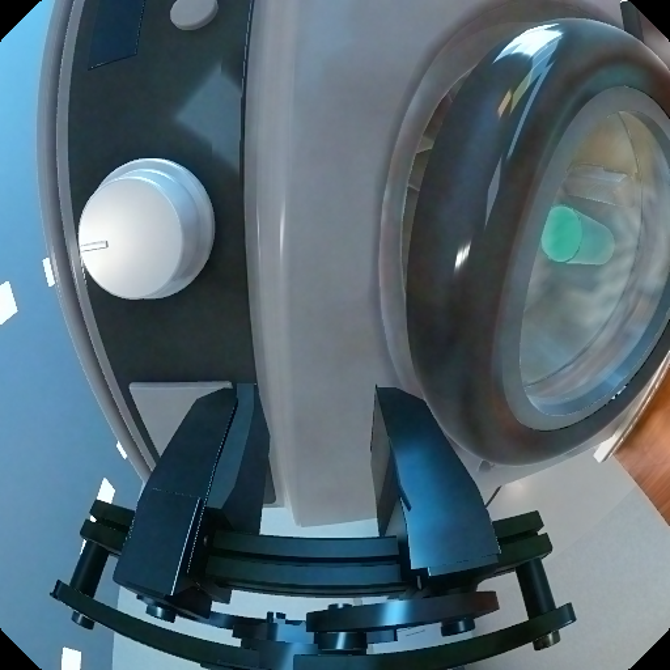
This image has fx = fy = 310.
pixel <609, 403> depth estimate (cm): 14.7
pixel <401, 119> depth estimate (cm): 7.5
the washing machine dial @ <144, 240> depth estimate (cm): 7.5
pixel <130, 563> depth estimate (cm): 3.1
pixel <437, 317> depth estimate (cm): 8.7
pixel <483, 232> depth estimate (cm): 6.9
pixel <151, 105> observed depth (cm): 6.8
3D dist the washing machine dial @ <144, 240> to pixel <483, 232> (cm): 9.4
